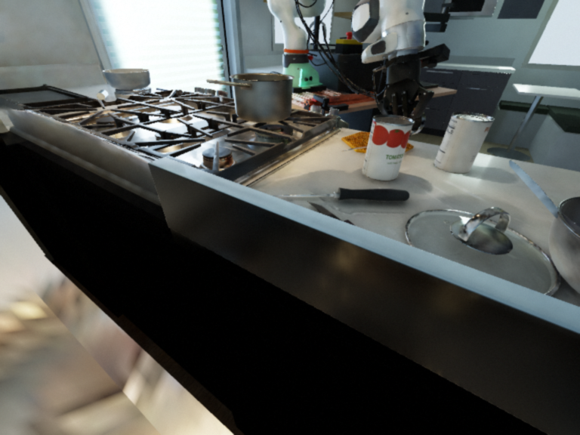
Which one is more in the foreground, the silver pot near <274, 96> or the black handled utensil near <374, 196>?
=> That's the black handled utensil.
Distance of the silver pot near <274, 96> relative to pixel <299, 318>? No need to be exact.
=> approx 22 inches
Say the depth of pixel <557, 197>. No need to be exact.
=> Somewhere near 19 inches.
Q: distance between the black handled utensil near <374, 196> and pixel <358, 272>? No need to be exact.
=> Approximately 10 inches.
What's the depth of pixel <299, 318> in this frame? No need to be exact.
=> Pixel <299, 318> sits about 12 inches away.
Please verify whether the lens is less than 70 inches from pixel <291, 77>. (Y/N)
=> Y
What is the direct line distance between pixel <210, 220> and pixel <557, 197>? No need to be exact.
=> Estimated: 25 inches.
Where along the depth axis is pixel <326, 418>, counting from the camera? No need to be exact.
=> Approximately 16 inches.
